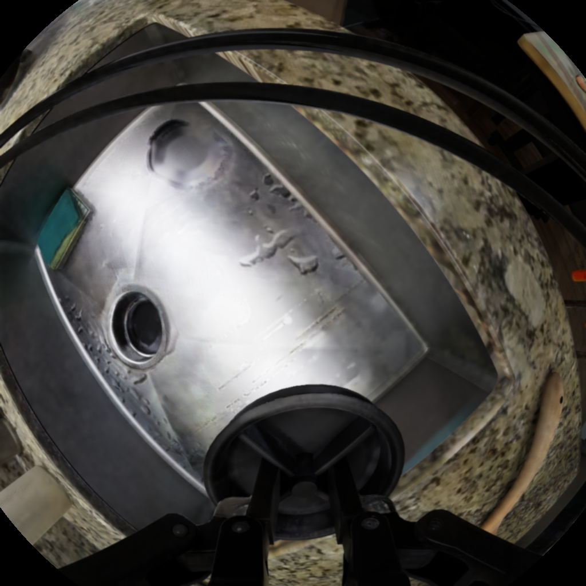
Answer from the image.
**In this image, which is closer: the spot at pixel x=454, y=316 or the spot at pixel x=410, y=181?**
the spot at pixel x=410, y=181

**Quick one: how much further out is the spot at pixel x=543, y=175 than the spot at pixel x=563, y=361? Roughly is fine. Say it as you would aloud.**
eleven centimetres

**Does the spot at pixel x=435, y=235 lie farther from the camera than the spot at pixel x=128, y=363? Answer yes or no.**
no

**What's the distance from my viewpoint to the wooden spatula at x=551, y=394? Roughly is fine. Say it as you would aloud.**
eleven centimetres

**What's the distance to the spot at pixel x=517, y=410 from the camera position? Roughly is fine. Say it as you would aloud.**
twelve centimetres

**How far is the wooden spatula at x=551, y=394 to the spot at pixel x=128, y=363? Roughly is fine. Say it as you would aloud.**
forty-seven centimetres

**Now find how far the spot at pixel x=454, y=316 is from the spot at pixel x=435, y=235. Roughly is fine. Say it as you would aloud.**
eight centimetres

